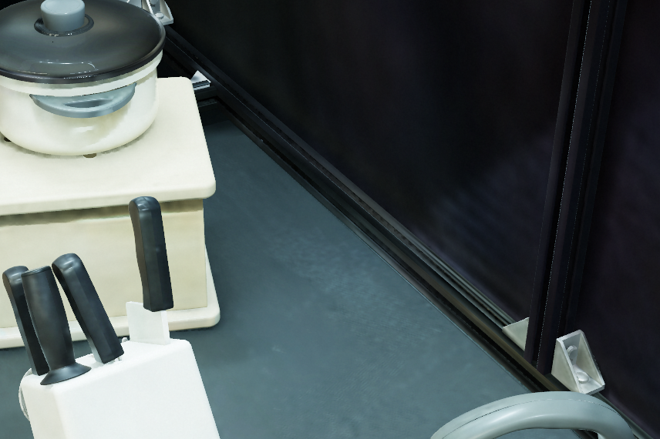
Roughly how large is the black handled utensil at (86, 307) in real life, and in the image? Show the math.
True span ~ 5.6 cm
Edge pixels: (62, 254), (112, 361)
Apparent span = sqrt((112 - 62)**2 + (361 - 254)**2) = 118 px
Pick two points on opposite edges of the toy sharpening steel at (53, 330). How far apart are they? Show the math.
True span ~ 5.4 cm
Edge pixels: (38, 267), (66, 380)
Apparent span = sqrt((66 - 38)**2 + (380 - 267)**2) = 116 px
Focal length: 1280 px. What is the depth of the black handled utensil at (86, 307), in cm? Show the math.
Depth = focal length * true span / apparent span = 1280 * 5.6 / 118 = 60.7 cm
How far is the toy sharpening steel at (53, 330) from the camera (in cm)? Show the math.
Depth = focal length * true span / apparent span = 1280 * 5.4 / 116 = 59.6 cm
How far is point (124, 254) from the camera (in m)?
0.81
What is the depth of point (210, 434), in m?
0.61
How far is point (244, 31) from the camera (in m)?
1.07
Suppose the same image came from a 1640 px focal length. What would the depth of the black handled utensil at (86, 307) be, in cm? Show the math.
Depth = focal length * true span / apparent span = 1640 * 5.6 / 118 = 77.8 cm
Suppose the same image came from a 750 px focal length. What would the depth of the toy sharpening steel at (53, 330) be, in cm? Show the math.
Depth = focal length * true span / apparent span = 750 * 5.4 / 116 = 34.9 cm
